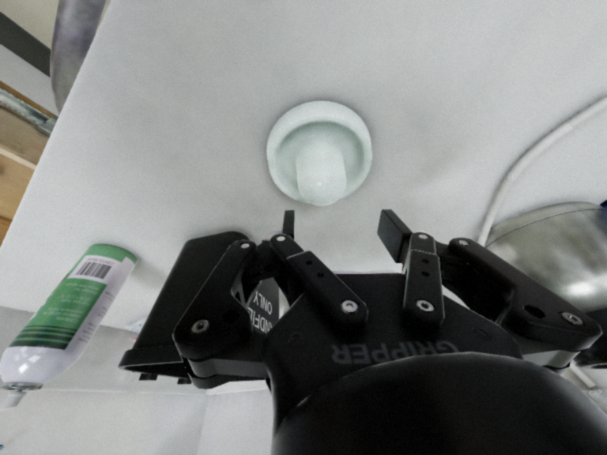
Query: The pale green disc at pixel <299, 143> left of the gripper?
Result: Yep
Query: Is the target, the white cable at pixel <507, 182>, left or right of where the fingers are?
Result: Right
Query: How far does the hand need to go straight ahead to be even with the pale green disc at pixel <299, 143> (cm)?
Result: About 6.6 cm
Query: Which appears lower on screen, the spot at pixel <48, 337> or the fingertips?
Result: The spot at pixel <48, 337>
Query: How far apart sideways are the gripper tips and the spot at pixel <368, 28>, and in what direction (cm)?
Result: Right by 2.2 cm
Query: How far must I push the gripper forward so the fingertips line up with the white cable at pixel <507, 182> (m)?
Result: About 0.084 m
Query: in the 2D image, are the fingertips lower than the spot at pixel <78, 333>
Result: Nope
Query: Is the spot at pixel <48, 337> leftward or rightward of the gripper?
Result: Left
